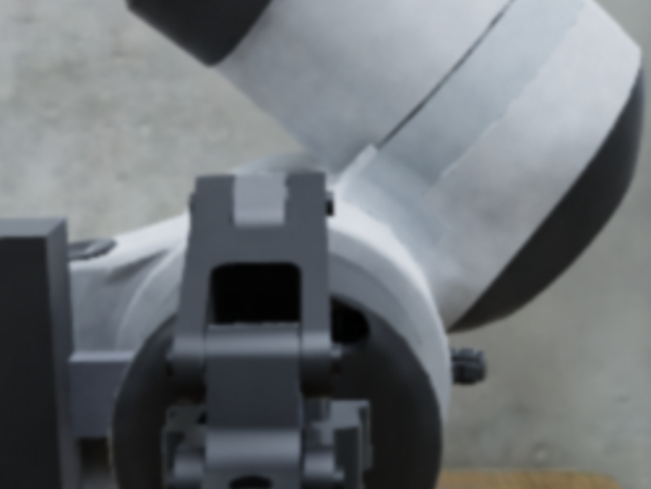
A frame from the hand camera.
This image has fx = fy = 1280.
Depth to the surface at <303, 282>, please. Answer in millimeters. 208 mm.
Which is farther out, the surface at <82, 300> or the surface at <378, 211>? The surface at <378, 211>.
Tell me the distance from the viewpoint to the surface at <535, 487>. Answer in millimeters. 924 mm.
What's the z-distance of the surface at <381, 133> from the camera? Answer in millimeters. 375 mm.
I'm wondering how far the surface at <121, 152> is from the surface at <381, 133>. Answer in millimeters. 608 mm.
